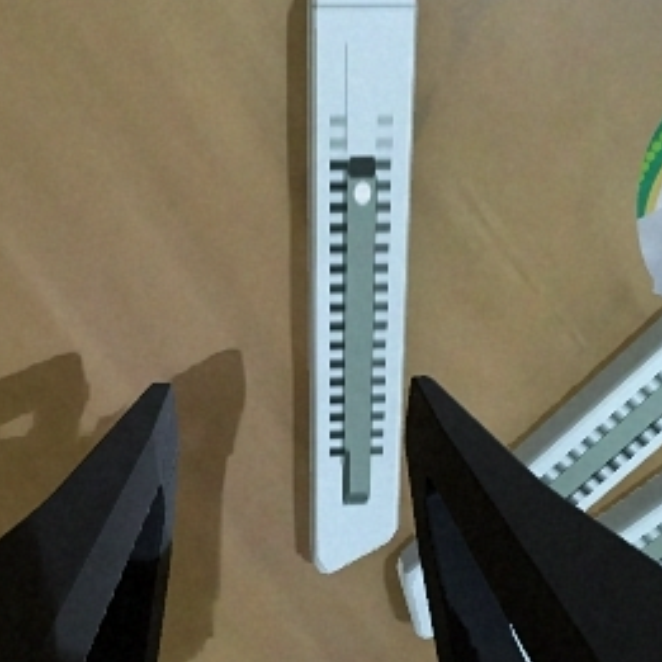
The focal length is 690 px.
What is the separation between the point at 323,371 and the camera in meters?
0.168

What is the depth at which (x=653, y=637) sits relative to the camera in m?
0.056

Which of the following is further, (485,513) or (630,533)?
(630,533)

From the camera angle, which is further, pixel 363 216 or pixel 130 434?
pixel 363 216

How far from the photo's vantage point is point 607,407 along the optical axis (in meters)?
0.179

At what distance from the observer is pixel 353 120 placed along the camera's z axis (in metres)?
0.144

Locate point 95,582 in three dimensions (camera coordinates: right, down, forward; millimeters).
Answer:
(-22, 23, 68)

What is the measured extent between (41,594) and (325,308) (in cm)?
10.8

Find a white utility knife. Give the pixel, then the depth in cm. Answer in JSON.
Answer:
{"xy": [366, 336], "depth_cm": 16.5}

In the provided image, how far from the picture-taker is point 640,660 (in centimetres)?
5.4

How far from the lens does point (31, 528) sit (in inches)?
2.69

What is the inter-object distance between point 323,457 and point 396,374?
29 millimetres

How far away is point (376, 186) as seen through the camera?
15.0 centimetres

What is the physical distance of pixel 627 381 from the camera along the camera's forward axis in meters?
0.177

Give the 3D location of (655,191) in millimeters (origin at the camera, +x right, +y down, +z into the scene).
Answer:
(79, -35, 168)
